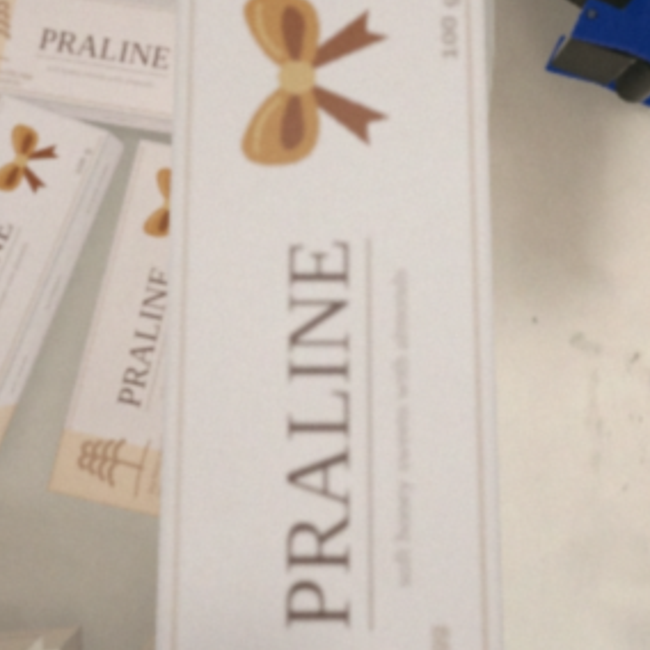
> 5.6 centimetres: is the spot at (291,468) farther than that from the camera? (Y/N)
Y.
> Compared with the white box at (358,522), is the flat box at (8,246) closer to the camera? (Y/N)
N.
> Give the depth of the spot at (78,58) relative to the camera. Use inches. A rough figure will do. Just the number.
11
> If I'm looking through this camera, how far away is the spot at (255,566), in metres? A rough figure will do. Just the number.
0.10
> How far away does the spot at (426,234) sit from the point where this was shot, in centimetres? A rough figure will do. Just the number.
10
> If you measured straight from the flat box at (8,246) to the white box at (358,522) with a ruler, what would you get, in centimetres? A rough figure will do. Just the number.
23
